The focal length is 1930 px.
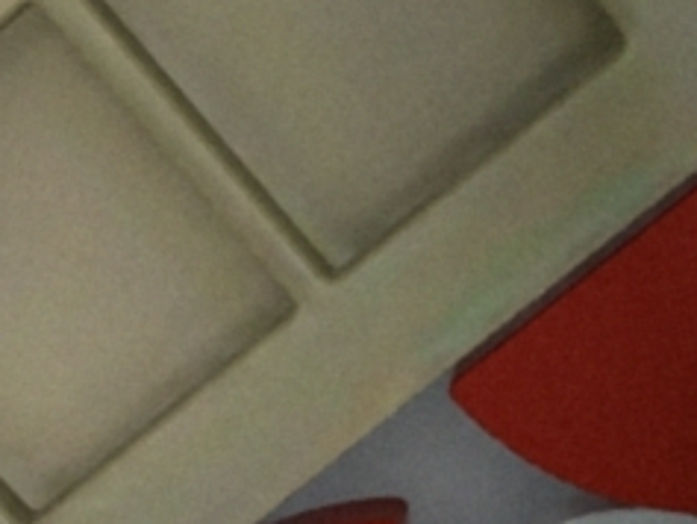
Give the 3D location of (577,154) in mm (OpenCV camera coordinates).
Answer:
(15, -7, 125)

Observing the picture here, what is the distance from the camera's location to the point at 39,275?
5.32 inches

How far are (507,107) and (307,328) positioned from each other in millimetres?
20

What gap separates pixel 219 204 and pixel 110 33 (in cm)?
1.3

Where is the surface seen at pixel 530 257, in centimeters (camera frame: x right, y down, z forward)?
(1.2, 0.0, 12.7)

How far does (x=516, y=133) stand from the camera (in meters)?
0.13

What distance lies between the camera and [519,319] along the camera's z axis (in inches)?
5.17

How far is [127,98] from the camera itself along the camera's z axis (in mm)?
128

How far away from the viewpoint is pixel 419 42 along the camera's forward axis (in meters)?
0.13

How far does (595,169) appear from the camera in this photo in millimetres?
125

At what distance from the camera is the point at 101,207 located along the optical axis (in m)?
0.13

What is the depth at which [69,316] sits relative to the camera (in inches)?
5.34

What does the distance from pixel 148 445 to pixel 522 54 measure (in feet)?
0.12

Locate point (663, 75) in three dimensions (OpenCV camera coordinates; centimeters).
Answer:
(2.0, -1.2, 12.3)

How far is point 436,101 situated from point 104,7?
22 mm

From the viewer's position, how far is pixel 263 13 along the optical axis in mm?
128
